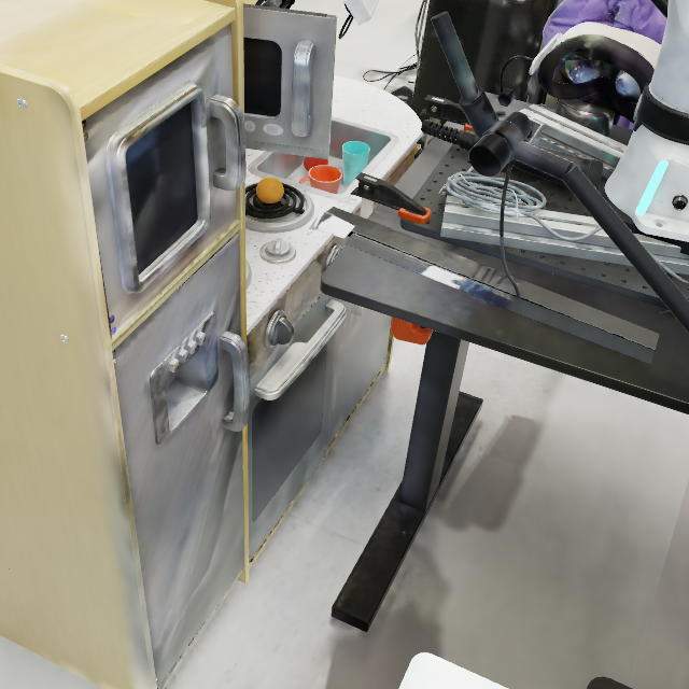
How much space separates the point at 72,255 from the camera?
0.852 m

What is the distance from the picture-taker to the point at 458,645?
1.529 metres

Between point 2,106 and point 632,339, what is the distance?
698mm

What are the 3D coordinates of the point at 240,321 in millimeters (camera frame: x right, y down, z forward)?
(-135, -30, 1205)

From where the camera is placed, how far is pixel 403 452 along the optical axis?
184.5cm

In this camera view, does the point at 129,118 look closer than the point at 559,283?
Yes

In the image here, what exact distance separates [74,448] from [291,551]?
2.239 feet

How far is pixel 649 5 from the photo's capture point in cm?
217.9

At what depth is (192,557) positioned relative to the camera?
4.376 ft

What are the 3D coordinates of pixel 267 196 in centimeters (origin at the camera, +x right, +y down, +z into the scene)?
(-11.8, -22.7, 142.3)

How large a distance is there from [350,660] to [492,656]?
23.4 centimetres

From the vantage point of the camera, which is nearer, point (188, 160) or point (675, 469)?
point (188, 160)

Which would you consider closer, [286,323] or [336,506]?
[286,323]

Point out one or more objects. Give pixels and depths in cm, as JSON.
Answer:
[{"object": "control knob", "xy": [281, 337], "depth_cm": 131.9}]

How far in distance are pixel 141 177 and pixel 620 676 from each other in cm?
113.3

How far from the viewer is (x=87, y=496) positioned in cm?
110.2

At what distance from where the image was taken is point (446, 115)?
1381mm

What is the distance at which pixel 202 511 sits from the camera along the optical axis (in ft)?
4.305
